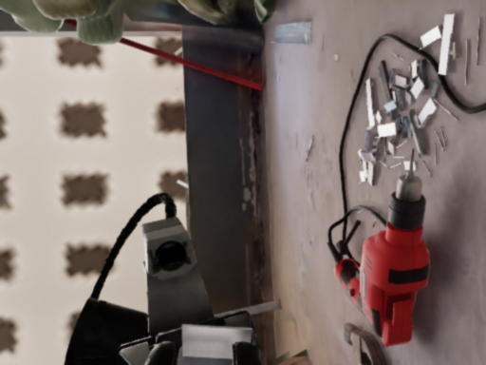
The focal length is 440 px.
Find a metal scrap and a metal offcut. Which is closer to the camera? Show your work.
Metal scrap: at (383, 76), depth: about 64.4 cm
Metal offcut: at (448, 36), depth: about 48.0 cm
Compare the depths: 48.0 < 64.4
Closer to the camera: metal offcut
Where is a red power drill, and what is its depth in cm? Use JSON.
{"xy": [400, 279], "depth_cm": 52.1}
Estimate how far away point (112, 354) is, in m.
0.37
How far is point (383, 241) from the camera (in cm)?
53.2
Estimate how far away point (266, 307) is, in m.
1.47
